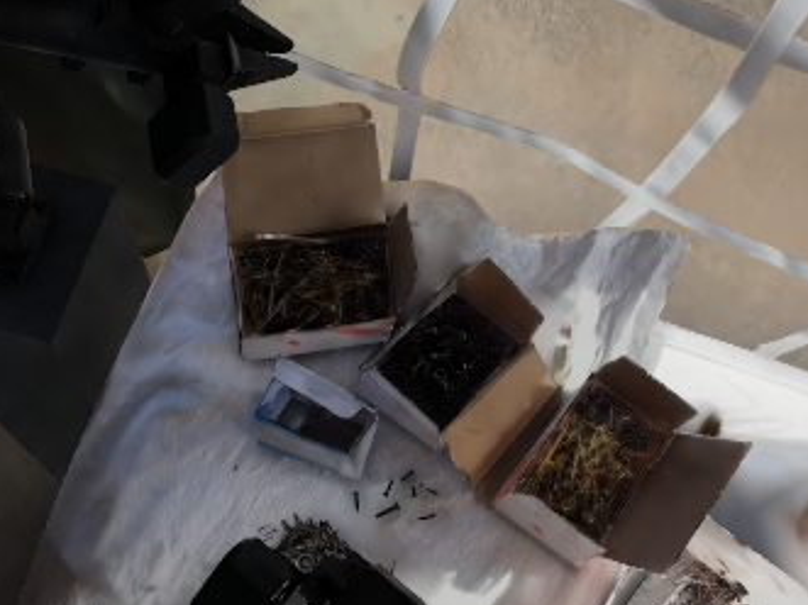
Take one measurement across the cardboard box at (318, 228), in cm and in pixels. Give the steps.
Actual size ≈ 18.5 cm
Edges: (304, 107), (333, 348)
Size in the image = √((333 - 304)² + (348 - 107)²) = 243 px
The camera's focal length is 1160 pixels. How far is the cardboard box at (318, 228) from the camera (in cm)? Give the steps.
Distance = focal length · actual size / size in the image = 1160 · 18.5 / 243 = 88.3 cm
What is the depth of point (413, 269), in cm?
85.1
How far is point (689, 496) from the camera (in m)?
0.834
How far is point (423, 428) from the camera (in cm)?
86.9
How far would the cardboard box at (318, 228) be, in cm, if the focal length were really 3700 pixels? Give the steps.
Distance = focal length · actual size / size in the image = 3700 · 18.5 / 243 = 281.7 cm
